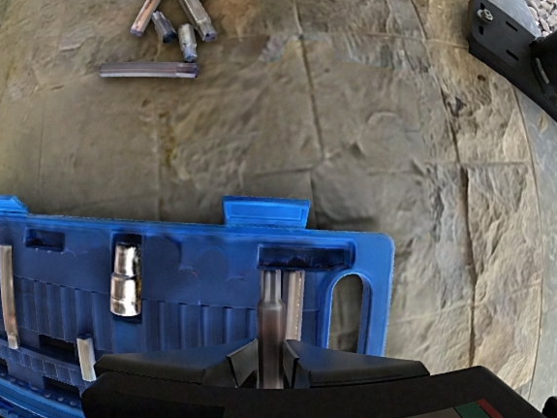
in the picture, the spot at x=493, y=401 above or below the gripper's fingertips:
below
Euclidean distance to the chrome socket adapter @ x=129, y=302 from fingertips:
3.3 inches
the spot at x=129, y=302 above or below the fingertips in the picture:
above
